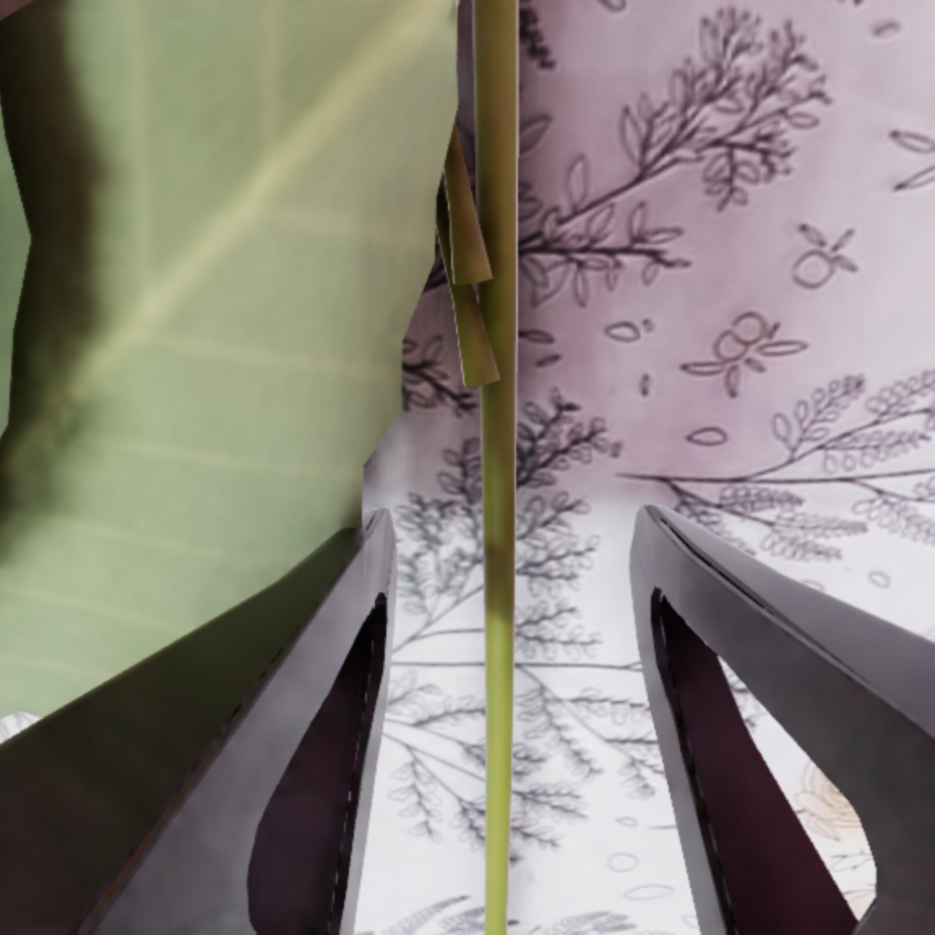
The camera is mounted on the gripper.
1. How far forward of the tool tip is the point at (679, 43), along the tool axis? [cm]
2.9
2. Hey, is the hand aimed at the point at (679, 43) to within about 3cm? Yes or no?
No.
